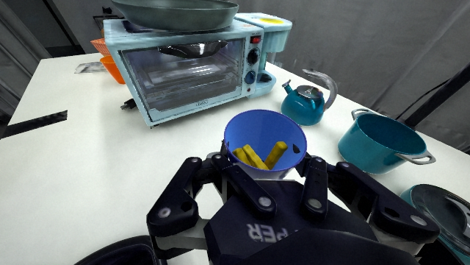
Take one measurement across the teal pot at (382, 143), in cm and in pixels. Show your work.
Physical size ≈ 12.5 cm
Opposite edges: (377, 174), (399, 122)
Apparent size = √((399 - 377)² + (174 - 122)²) = 56 px
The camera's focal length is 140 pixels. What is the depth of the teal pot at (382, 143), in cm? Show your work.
Depth = focal length × physical size / apparent size = 140 × 12.5 / 56 = 31.2 cm
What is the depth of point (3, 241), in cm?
20.4
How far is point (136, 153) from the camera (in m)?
0.317
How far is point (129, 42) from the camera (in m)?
0.228
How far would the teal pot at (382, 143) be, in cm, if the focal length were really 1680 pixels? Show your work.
Depth = focal length × physical size / apparent size = 1680 × 12.5 / 56 = 375.0 cm
